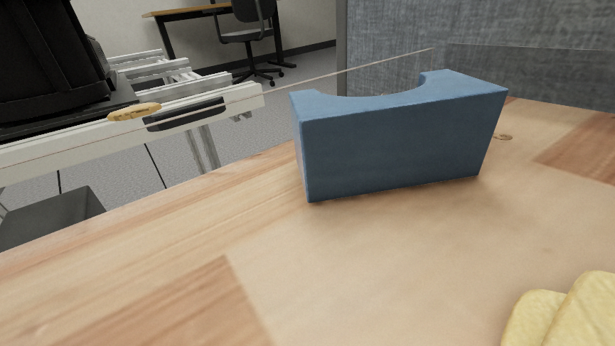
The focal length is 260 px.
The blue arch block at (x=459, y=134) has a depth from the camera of 79 mm.
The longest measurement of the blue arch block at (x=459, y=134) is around 62 mm.
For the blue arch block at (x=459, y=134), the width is 31 mm.
